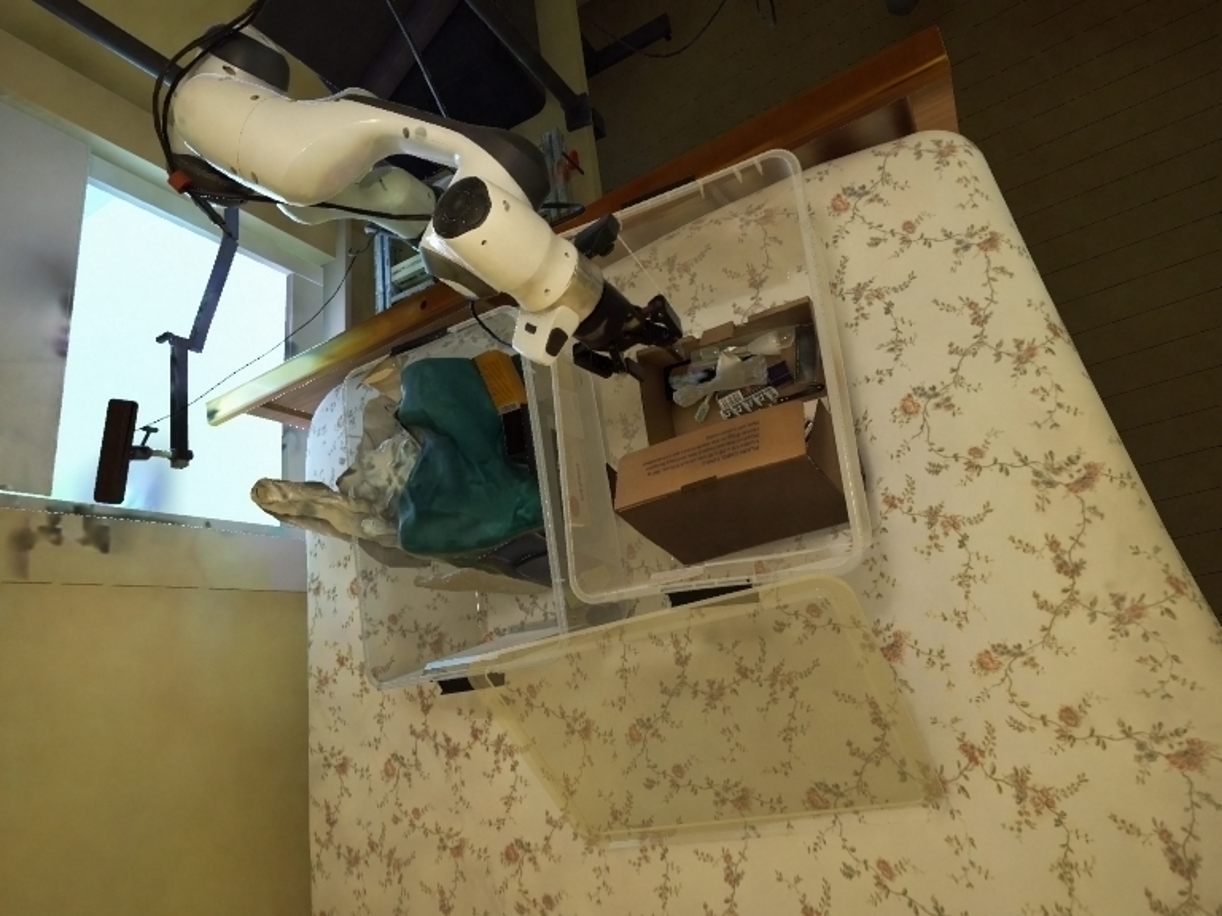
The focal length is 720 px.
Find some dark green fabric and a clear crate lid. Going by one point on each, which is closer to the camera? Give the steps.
Dark green fabric: pixel (465, 514), depth ≈ 113.4 cm
Clear crate lid: pixel (772, 690), depth ≈ 90.1 cm
Comparison: 90.1 < 113.4
Answer: clear crate lid
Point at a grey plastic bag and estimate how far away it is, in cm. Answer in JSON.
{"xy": [400, 455], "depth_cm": 124.6}
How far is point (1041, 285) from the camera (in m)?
1.004
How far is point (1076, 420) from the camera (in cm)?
92.4
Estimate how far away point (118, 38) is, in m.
1.235
